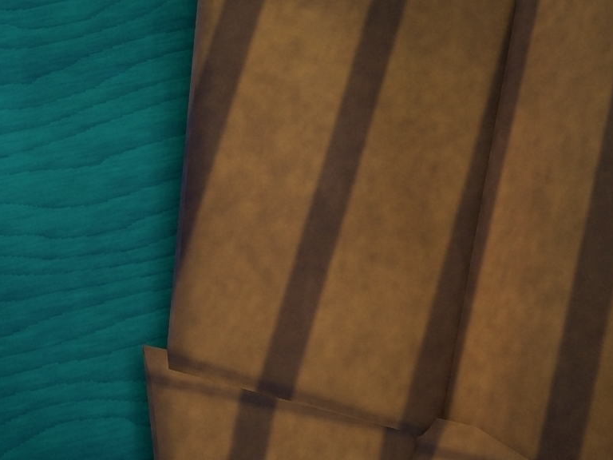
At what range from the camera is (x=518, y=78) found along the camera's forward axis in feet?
0.566

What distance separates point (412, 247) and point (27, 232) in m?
0.072

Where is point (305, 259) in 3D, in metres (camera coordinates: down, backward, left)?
(0.005, -0.171, 0.000)

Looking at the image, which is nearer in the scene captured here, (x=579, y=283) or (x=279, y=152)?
(x=579, y=283)

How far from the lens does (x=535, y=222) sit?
0.163 m

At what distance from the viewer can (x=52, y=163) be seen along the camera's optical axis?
180 mm

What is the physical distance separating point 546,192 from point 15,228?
97 mm

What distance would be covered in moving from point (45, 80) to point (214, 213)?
0.045m

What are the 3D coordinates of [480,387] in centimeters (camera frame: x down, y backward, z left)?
(2.7, -16.2, -3.0)

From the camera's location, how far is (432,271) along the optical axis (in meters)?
0.170

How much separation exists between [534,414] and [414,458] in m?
0.023

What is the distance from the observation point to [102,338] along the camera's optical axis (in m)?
0.173

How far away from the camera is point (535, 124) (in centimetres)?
16.7

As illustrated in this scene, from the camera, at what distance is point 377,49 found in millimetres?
177

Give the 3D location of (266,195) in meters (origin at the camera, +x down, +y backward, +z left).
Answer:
(-0.006, -0.173, 0.007)

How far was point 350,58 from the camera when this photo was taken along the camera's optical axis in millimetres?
177

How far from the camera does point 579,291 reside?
154 mm

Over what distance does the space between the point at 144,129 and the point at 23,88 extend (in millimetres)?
25

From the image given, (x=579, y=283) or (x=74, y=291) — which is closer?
(x=579, y=283)

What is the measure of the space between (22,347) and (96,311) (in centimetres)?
1.5
